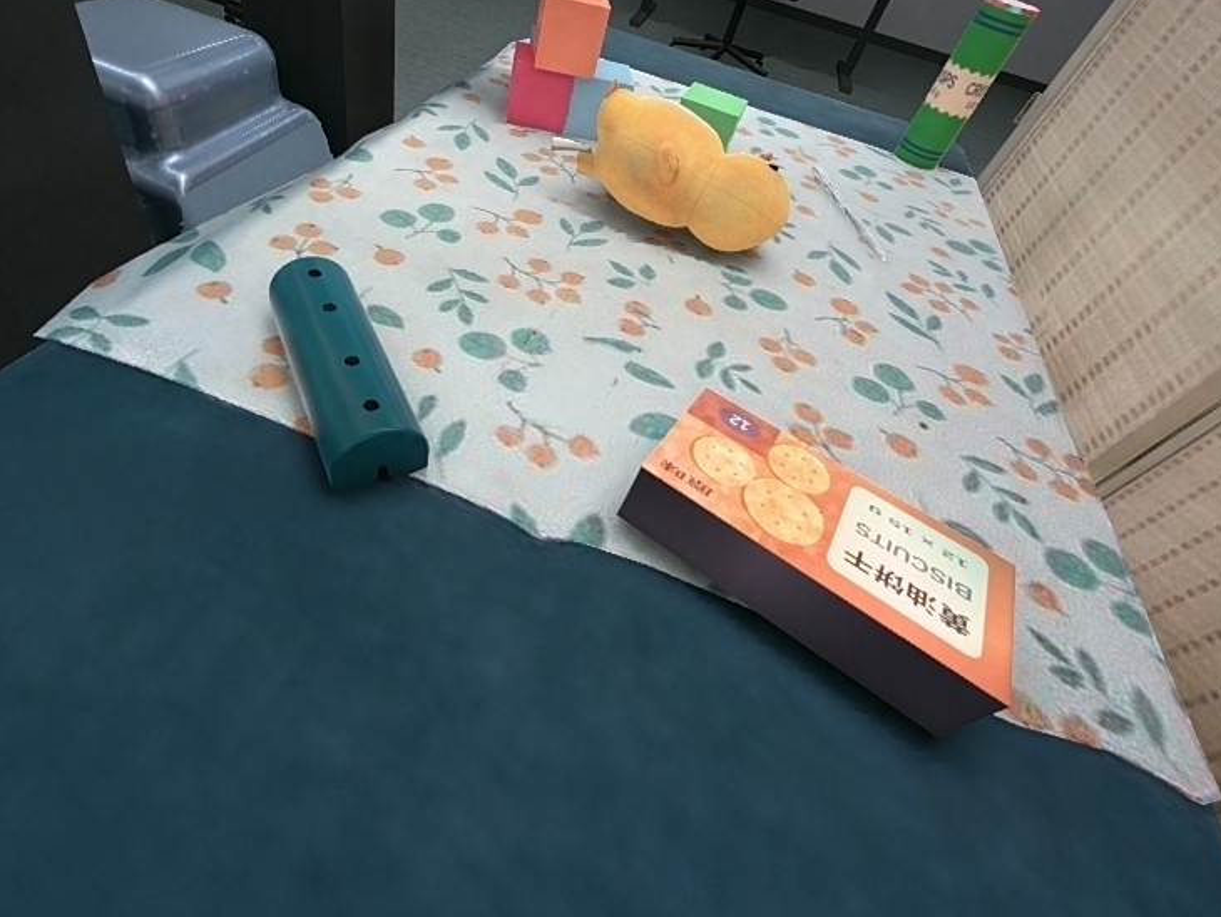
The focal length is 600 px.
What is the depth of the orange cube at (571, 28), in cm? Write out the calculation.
Physical span ≈ 7.4 cm
Edge pixels: (537, 21), (603, 35)
Apparent span = √((603 - 537)² + (35 - 21)²) = 67 px
Depth = focal length · physical span / apparent span = 600 · 7.4 / 67 = 66.3 cm
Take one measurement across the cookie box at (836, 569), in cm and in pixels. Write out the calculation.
Physical span ≈ 10.4 cm
Edge pixels: (791, 635), (889, 493)
Apparent span = √((889 - 791)² + (635 - 493)²) = 173 px
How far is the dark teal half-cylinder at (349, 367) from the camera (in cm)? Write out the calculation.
Physical span ≈ 5.8 cm
Edge pixels: (296, 386), (386, 355)
Apparent span = √((386 - 296)² + (386 - 355)²) = 95 px
Depth = focal length · physical span / apparent span = 600 · 5.8 / 95 = 36.6 cm
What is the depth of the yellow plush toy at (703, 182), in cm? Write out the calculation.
Physical span ≈ 20.3 cm
Edge pixels: (597, 127), (784, 225)
Apparent span = √((784 - 597)² + (225 - 127)²) = 211 px
Depth = focal length · physical span / apparent span = 600 · 20.3 / 211 = 57.7 cm
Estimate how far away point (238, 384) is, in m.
0.39
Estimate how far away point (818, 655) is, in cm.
33.7
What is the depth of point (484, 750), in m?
0.27
